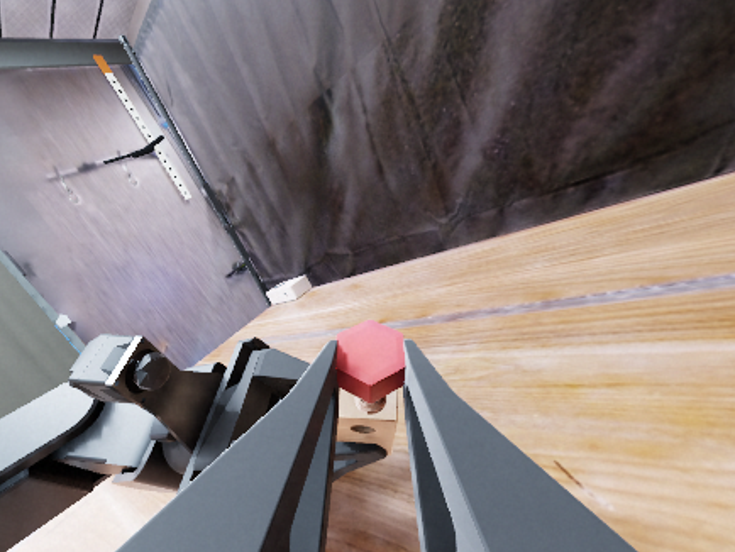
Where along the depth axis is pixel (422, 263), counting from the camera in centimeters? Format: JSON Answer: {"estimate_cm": 69.5}
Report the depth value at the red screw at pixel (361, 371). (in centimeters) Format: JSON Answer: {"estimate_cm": 9.6}
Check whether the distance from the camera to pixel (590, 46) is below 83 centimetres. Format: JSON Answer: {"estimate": true}
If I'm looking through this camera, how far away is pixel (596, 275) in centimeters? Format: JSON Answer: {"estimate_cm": 36.3}
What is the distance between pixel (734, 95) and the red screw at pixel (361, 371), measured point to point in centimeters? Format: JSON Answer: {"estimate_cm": 60.9}
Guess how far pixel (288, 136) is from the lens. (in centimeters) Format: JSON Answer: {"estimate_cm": 78.9}
